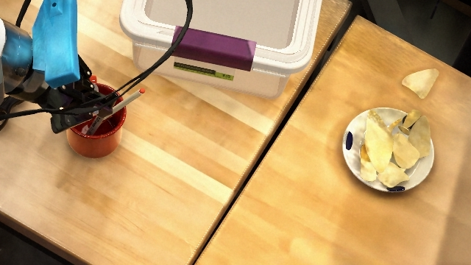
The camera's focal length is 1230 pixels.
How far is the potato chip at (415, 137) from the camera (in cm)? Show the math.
Actual size ≈ 3.2 cm
Edges: (408, 137), (430, 137)
Size in the image = 430 - 408 = 22 px
Depth = focal length × actual size / size in the image = 1230 × 3.2 / 22 = 178.9 cm
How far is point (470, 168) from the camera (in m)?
1.844
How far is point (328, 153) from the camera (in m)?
1.830
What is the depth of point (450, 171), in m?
1.839
